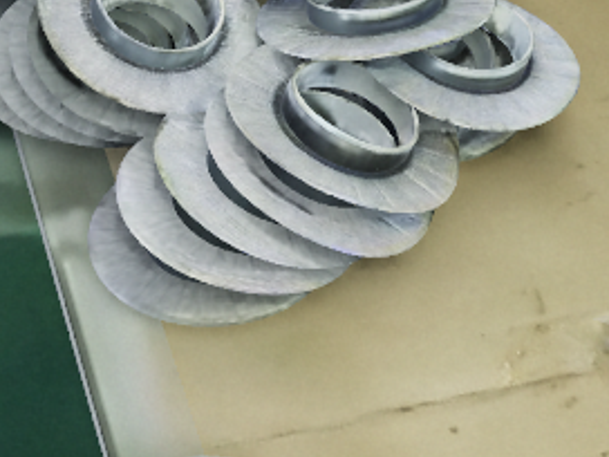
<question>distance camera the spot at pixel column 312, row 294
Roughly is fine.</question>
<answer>roughly 85 centimetres</answer>
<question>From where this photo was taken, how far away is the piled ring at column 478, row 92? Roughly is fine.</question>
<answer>roughly 89 centimetres</answer>
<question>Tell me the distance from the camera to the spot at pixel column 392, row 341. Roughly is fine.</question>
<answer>roughly 83 centimetres</answer>
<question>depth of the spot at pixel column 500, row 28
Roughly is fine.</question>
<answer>roughly 93 centimetres</answer>
